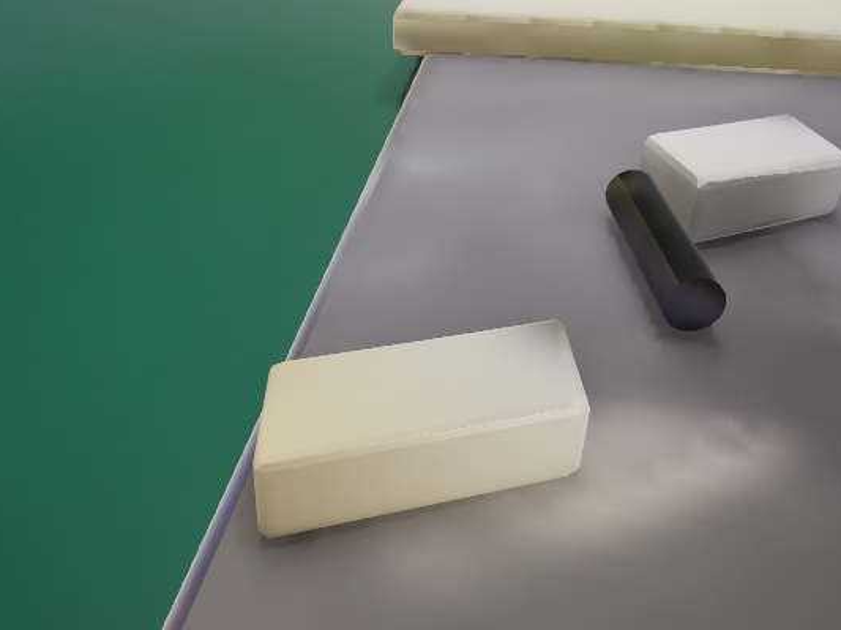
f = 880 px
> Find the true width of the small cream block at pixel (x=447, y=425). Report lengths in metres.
0.028 m
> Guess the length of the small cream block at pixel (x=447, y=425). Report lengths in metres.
0.053 m
